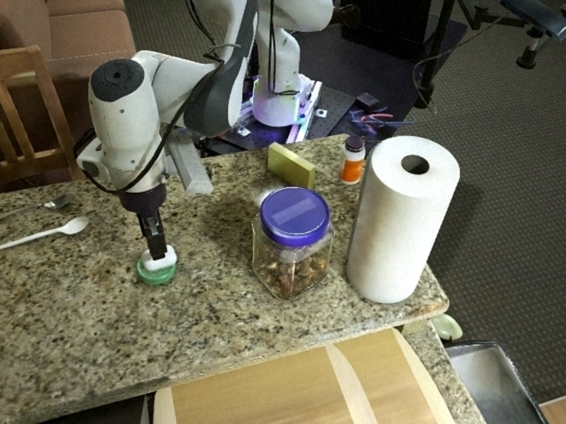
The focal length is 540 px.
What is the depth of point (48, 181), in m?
2.14
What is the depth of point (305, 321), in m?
0.94
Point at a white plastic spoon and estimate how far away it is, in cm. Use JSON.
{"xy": [74, 225], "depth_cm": 105.9}
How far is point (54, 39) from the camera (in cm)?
243.6
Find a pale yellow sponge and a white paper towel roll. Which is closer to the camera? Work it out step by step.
Pale yellow sponge: pixel (302, 177), depth ≈ 112.7 cm
White paper towel roll: pixel (406, 231), depth ≈ 82.2 cm
Comparison: 82.2 < 112.7
Closer: white paper towel roll
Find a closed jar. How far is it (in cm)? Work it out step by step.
Pixel: (275, 268)
Edge pixels: (253, 255), (328, 262)
Size in the image = sqrt((328 - 253)^2 + (262 - 255)^2) = 75 px
Actual size ≈ 13.6 cm
Distance = focal length * actual size / size in the image = 540 * 13.6 / 75 = 97.9 cm
